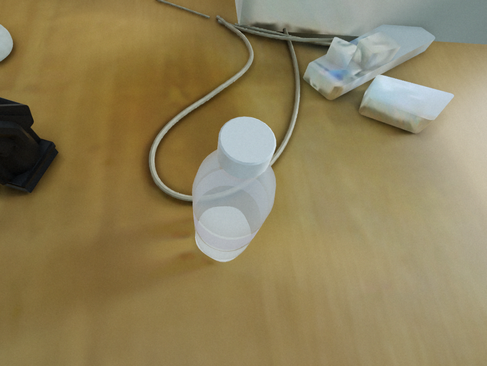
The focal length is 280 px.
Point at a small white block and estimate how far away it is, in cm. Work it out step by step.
Location: (394, 104)
Opposite edges: (399, 128), (411, 82)
Size in the image = sqrt((411 - 399)^2 + (128 - 82)^2) = 48 px
Actual size ≈ 8.0 cm
Distance from the camera = focal length * actual size / size in the image = 280 * 8.0 / 48 = 46.7 cm
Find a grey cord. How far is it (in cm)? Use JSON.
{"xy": [197, 104], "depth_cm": 42.2}
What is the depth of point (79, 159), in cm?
36.4
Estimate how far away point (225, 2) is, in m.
0.552
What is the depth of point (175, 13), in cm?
51.7
